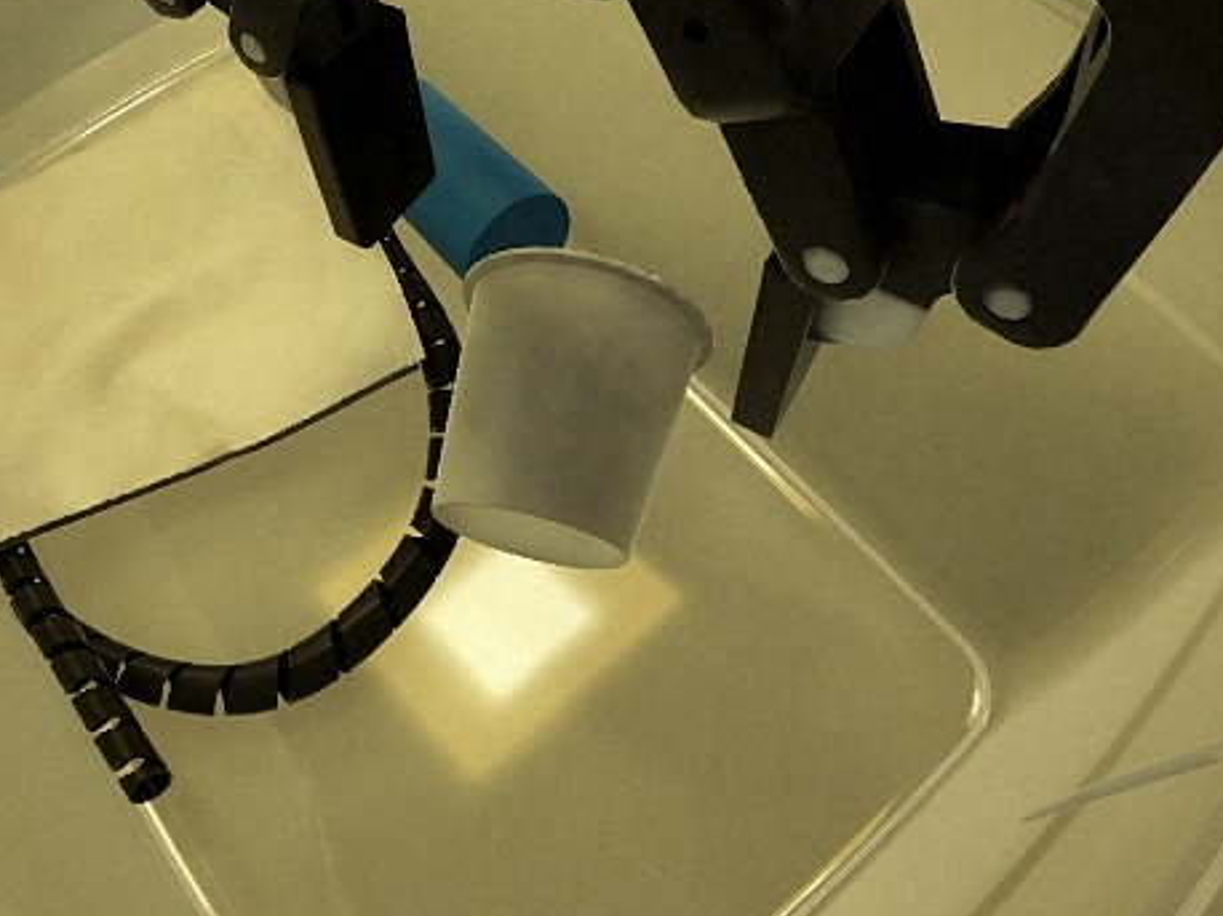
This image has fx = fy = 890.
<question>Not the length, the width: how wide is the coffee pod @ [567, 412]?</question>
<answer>3.9 centimeters.</answer>
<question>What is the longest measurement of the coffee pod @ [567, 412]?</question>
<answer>5.6 centimeters.</answer>
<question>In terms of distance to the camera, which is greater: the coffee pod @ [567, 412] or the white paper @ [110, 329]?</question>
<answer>The white paper.</answer>
